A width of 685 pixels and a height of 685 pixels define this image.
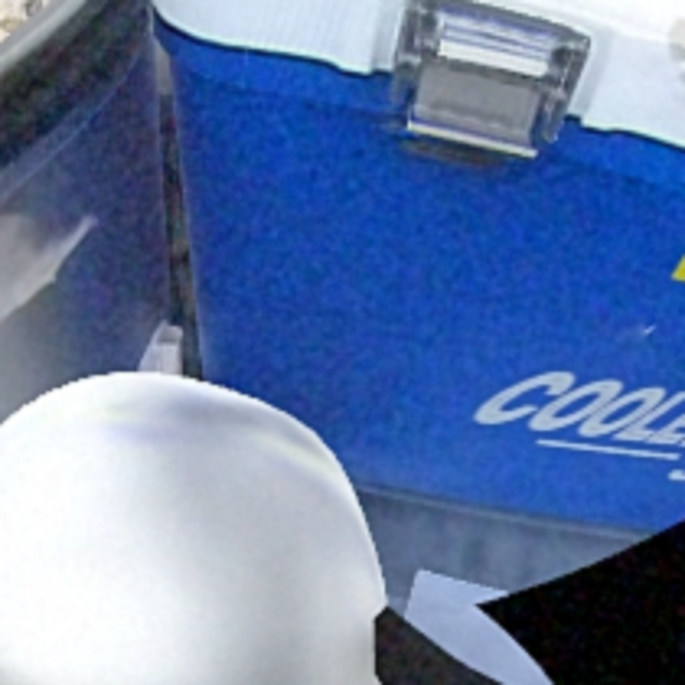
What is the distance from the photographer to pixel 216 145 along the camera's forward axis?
216 millimetres

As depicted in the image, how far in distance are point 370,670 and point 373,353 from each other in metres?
0.201

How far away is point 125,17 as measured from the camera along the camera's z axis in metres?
0.196

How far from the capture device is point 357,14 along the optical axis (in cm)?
16.4

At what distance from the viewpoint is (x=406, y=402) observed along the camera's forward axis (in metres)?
0.332

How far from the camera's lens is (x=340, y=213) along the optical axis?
23.1 cm

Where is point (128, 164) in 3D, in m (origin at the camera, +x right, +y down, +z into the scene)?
(-0.082, -0.069, 0.252)

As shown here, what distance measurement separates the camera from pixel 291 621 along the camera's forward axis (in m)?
0.101

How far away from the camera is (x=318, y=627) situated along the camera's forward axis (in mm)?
103

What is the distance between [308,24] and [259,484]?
12.1cm

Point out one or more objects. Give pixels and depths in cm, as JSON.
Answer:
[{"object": "wrapped rice cake", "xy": [197, 536], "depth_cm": 10.2}]

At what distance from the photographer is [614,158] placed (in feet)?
0.618

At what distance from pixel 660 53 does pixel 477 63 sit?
2.02 inches

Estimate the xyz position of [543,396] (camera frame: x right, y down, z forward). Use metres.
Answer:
(0.092, 0.025, 0.309)
